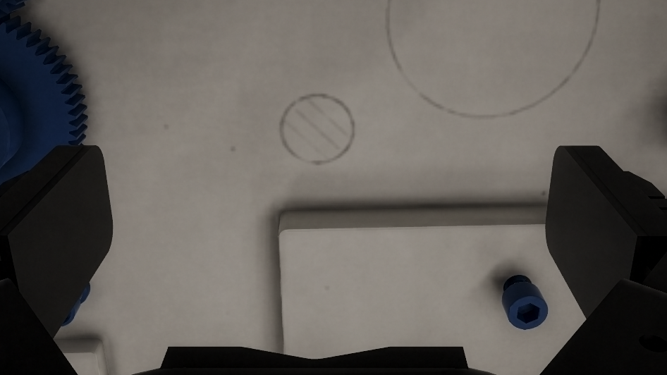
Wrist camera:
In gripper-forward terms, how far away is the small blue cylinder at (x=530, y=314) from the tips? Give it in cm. about 4.9 centimetres
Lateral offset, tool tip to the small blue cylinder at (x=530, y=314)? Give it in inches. right by 2.4 inches
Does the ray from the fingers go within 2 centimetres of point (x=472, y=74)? no
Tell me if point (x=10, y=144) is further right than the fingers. no
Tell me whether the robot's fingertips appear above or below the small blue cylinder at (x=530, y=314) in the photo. above
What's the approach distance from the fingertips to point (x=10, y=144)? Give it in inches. about 1.9 inches
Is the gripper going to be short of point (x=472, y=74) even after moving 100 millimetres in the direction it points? no
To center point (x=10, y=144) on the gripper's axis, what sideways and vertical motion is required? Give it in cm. left by 8.9 centimetres, then down by 1.2 centimetres
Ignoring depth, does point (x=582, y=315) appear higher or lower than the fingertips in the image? lower
